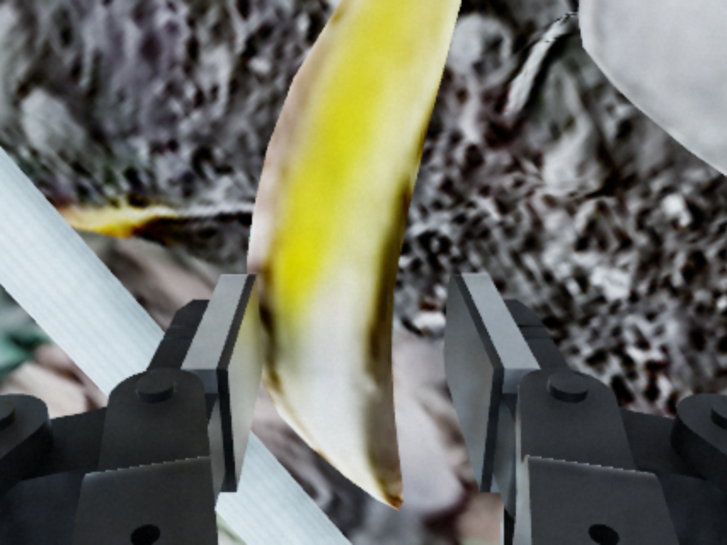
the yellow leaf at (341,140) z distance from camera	11 centimetres.
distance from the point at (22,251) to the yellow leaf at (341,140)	11 centimetres.
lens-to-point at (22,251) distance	17 centimetres.
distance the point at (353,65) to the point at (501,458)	7 centimetres.
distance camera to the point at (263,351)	13 centimetres.
